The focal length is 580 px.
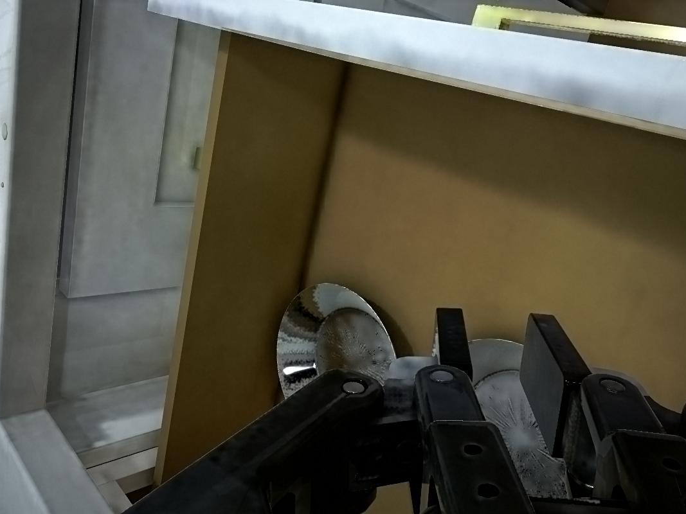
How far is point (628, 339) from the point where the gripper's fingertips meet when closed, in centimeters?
18.8

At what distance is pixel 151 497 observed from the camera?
8.4cm

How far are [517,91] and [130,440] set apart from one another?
43.5 cm

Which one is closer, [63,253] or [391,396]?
[391,396]

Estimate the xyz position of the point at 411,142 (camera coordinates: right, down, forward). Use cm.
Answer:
(4.8, -8.0, 40.7)

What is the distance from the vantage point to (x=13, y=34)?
368 mm

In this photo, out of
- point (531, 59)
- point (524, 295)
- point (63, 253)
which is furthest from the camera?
point (63, 253)

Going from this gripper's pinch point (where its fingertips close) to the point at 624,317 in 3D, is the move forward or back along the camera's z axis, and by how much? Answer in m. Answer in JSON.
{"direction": "forward", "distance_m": 0.149}

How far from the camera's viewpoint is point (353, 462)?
11.3 centimetres

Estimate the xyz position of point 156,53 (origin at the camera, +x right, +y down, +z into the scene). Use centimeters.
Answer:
(-14.0, -15.4, 44.2)

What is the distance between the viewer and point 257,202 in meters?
0.436

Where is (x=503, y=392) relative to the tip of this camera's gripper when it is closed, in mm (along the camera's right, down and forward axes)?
(60, 61, 203)

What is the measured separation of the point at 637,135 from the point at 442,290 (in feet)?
0.507

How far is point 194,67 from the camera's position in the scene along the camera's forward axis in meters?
0.471

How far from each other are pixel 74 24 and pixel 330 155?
19.7 centimetres

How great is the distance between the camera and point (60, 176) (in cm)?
41.8

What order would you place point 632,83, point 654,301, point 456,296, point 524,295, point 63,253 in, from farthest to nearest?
point 63,253 > point 456,296 > point 524,295 > point 654,301 > point 632,83

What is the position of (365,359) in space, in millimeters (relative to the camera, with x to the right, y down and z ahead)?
(18, 79, 450)

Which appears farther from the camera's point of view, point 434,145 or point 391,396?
point 434,145

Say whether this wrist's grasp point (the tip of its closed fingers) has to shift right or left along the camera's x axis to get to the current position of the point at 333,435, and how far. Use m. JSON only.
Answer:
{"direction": "left", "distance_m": 0.042}

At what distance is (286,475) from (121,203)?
16.38 inches

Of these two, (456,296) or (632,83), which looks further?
(456,296)

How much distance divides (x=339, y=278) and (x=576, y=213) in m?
0.198

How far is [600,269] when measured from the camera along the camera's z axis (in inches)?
12.61

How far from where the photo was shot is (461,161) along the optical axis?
1.243ft

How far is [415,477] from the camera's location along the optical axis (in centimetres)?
11.8

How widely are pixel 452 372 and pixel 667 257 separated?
22.7cm
